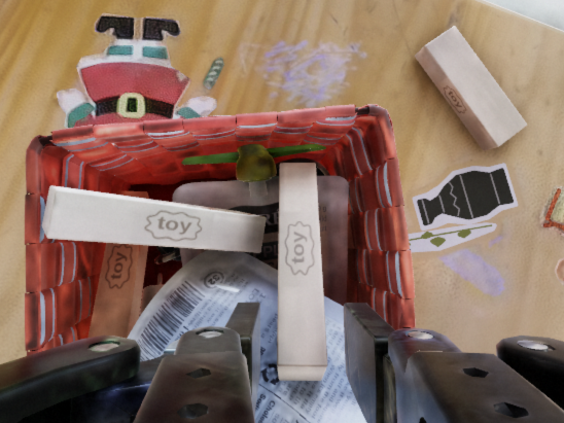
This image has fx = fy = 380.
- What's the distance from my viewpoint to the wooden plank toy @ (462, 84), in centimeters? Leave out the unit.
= 22.5
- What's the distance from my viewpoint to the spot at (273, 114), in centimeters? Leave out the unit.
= 13.9
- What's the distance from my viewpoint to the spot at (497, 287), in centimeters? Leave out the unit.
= 24.0
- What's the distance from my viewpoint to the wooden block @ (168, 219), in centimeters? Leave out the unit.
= 13.2
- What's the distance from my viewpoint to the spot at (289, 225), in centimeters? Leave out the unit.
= 13.8
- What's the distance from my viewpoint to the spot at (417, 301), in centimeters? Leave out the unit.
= 23.4
